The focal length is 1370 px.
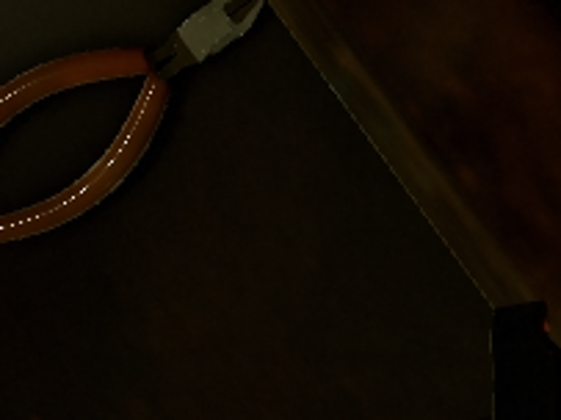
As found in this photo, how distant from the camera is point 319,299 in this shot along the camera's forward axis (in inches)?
19.20

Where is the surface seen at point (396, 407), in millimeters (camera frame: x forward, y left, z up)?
(493, -42, -71)

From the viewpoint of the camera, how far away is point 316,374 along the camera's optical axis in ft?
1.621

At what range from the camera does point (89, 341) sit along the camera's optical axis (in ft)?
1.649

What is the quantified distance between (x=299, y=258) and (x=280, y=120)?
50 mm

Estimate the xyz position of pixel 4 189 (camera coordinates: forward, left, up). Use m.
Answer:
(0.494, 0.096, 0.007)

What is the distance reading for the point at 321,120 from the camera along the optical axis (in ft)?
1.552

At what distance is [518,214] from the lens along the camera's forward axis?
0.213 metres

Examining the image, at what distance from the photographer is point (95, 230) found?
0.493 m

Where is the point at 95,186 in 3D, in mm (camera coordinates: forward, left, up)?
(478, 63, 8)

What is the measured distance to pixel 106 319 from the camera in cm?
50.0

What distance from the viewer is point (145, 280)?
0.495m

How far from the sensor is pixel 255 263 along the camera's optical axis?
0.488 metres
